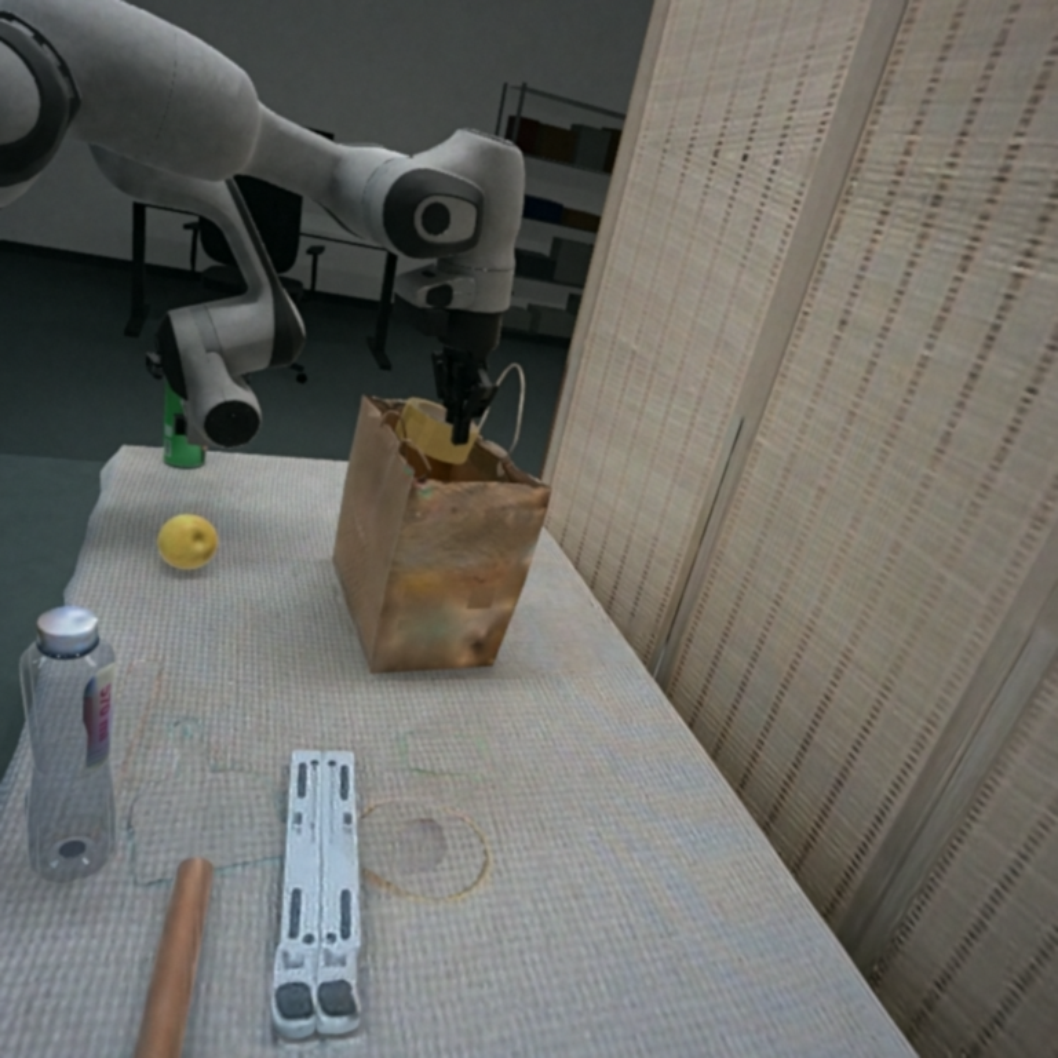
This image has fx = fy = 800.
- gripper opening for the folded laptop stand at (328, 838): 6.2 centimetres
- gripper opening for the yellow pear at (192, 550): 7.3 centimetres
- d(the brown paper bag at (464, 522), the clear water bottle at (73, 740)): 45.2 centimetres
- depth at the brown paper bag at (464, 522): 92.1 centimetres
